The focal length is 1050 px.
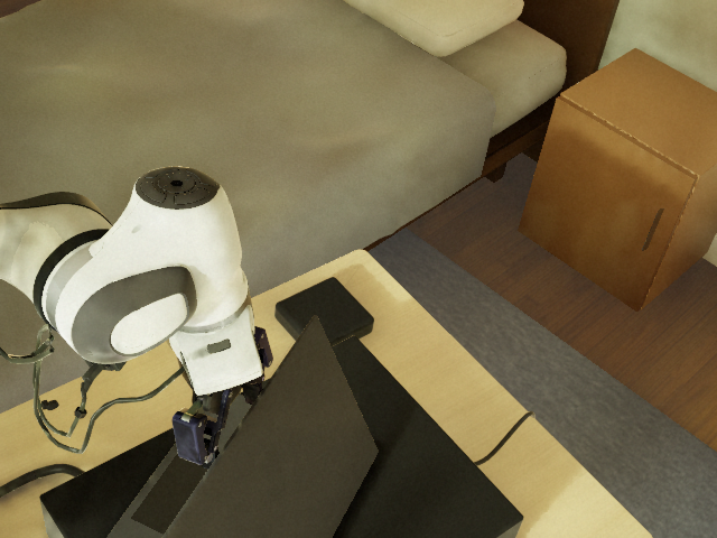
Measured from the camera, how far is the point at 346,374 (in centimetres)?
143.9

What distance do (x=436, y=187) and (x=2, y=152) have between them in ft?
3.686

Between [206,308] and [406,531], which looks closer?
[206,308]

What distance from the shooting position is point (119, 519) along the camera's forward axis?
1.248 meters

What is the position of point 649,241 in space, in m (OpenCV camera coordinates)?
(0.792, -0.075, 2.862)

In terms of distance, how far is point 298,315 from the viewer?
5.171 feet

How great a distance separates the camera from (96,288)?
847mm

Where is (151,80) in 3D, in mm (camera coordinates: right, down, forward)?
(-538, -491, 2733)

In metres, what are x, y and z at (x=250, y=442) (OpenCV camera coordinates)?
(-0.114, 0.182, 1.104)

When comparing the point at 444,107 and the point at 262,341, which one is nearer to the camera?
the point at 262,341

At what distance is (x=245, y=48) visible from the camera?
2.879 metres

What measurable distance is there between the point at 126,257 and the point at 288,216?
1.582m

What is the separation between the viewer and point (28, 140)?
250.6 cm

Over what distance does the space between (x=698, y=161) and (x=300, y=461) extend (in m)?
1.886

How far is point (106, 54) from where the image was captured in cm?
279.5

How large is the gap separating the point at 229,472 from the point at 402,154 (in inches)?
65.30

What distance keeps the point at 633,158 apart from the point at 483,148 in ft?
1.363

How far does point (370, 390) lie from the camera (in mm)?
1424

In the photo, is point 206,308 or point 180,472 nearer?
point 206,308

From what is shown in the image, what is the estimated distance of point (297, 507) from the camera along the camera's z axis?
3.862ft

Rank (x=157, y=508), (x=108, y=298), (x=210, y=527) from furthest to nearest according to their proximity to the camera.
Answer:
(x=157, y=508)
(x=210, y=527)
(x=108, y=298)

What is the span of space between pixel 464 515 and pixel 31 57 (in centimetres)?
194.3

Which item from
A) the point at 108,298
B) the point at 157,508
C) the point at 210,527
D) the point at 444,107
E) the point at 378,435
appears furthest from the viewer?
the point at 444,107
